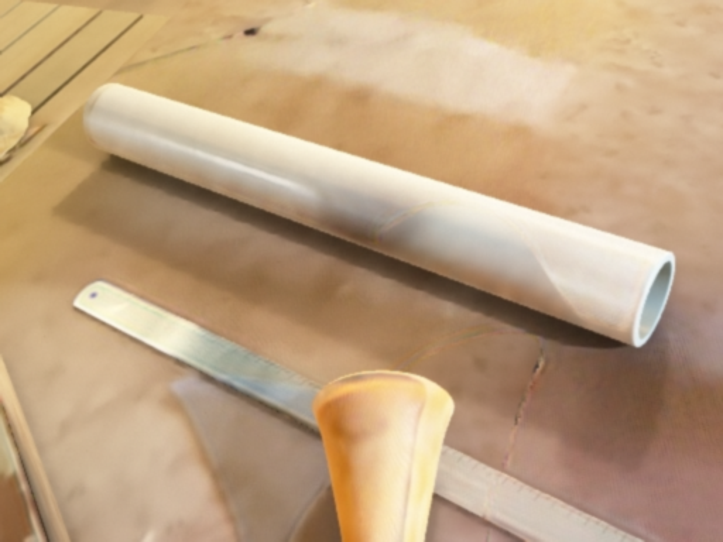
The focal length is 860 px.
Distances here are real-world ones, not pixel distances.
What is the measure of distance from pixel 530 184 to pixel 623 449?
0.237 m

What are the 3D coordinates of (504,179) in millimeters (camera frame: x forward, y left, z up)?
(660, -109, 70)

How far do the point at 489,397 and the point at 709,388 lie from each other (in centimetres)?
12.7

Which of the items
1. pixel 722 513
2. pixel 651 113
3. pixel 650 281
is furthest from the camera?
pixel 651 113

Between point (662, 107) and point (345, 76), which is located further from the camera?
point (345, 76)

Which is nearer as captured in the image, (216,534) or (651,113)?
(216,534)

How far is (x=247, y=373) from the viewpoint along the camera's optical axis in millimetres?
567

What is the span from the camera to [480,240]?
543 mm

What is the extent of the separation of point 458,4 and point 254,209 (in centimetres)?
32.6

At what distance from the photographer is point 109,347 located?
0.609 metres

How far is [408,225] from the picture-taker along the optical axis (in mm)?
570

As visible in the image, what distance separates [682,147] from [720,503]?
297 millimetres

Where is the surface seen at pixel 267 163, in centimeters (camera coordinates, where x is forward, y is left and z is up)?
(63.4, 6.9, 7.9)

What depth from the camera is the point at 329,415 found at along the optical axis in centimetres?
45.7

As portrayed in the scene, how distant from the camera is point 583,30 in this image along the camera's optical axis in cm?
78.4

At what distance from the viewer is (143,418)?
56.0 centimetres

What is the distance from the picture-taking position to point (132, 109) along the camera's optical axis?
71.3 cm
